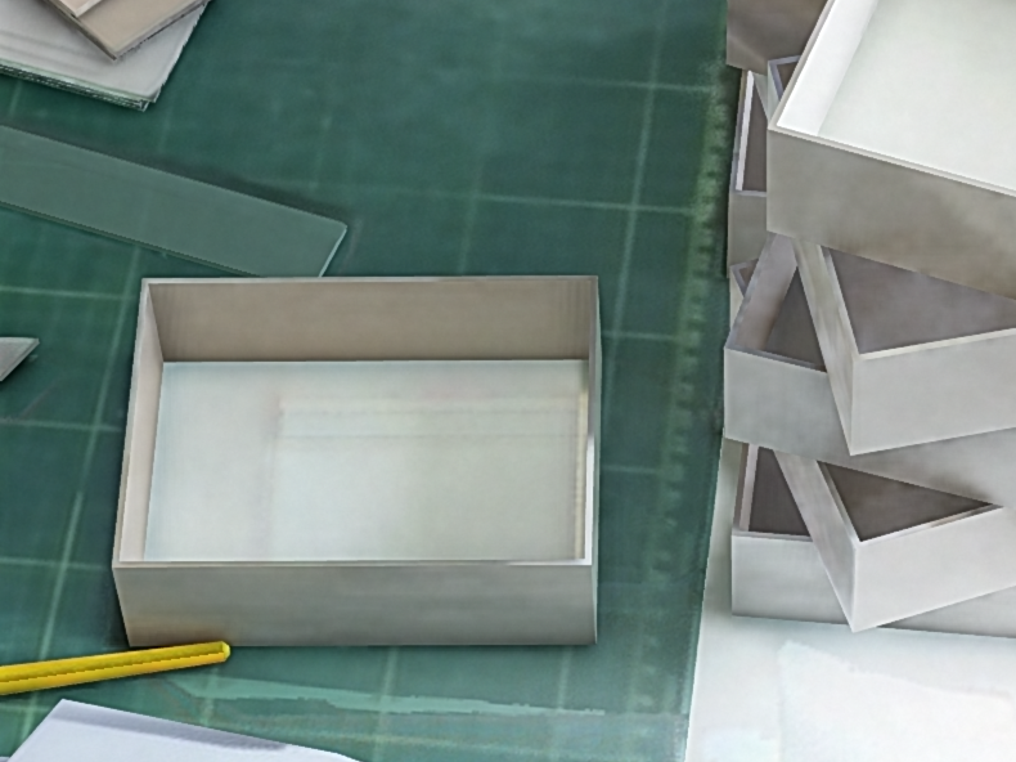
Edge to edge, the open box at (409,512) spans 5.5 inches.
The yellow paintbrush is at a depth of 45.1 inches.
